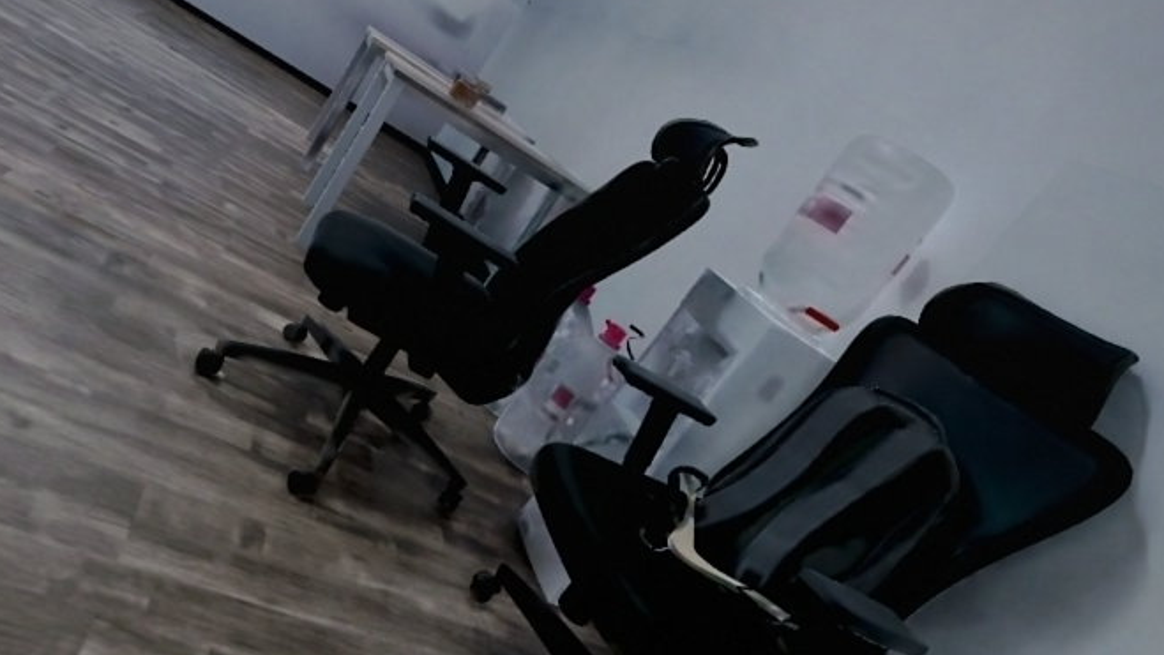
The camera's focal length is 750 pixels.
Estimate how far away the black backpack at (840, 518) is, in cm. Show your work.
True span: about 32.6 cm
Opposite edges: (771, 437), (889, 575)
Apparent span = sqrt((889 - 771)^2 + (575 - 437)^2) = 182 px
Depth = focal length * true span / apparent span = 750 * 32.6 / 182 = 134.3 cm
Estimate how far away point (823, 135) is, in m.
2.194
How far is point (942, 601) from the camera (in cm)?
131.5
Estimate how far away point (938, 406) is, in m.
1.367
